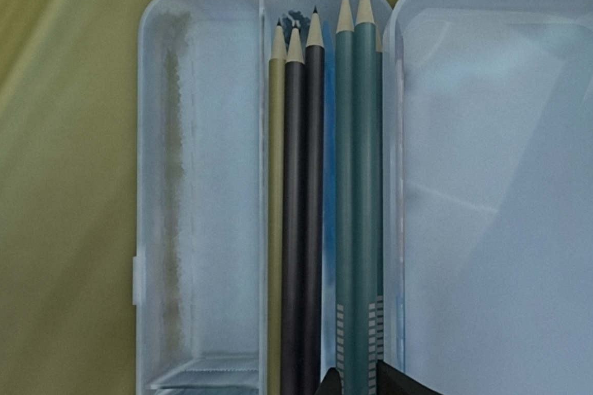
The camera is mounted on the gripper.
On the wrist cam picture, the surface at (550, 153) is away from where the fingers aim, vertically, by 8.1 cm up.
In the gripper's camera frame, the direction toward the surface at (504, 178) is up.
With respect to the gripper tips, the lateral displacement of the surface at (550, 153) is 7.5 cm right.
Moving straight along its axis, the tool tip reaches the level of the surface at (460, 273) after 0.6 cm.
